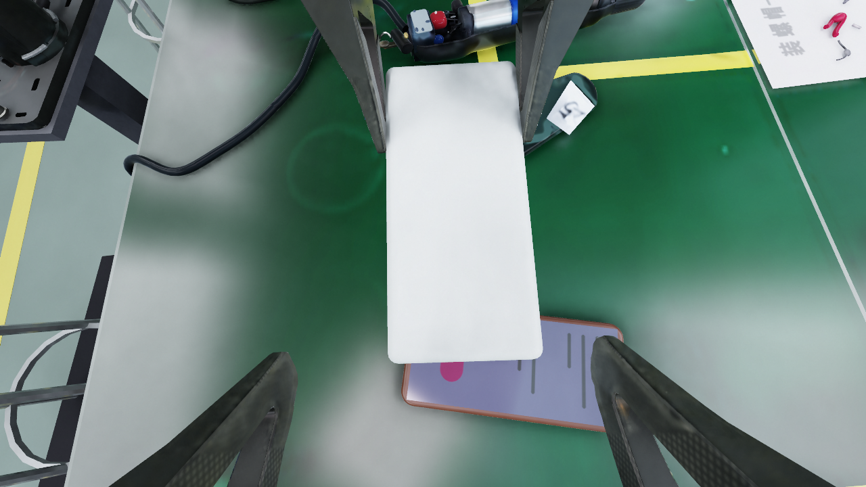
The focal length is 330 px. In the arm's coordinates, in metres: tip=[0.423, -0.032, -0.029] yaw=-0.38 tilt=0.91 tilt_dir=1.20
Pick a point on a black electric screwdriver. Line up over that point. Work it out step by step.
Black electric screwdriver: pixel (486, 34)
Where the gripper would land: (442, 351)
Gap right in the picture ≈ 0.051 m
Gap up in the picture ≈ 0.271 m
Picture right, in the arm's axes = (cos(yaw), sin(yaw)) = (cos(-0.38), sin(-0.38)) = (0.929, -0.371)
Picture up, in the arm's axes = (-sin(yaw), cos(yaw)) = (0.371, 0.929)
Move = gap right × picture right + gap up × picture up = 0.051 × (0.929, -0.371) + 0.271 × (0.371, 0.929) = (0.148, 0.233) m
Target = tip + move = (0.423, -0.032) + (0.148, 0.233) = (0.571, 0.201) m
Length of the move = √(0.148² + 0.233²) = 0.276 m
Lined up to begin with (within 0.02 m)? 0.276 ≥ 0.02, so no
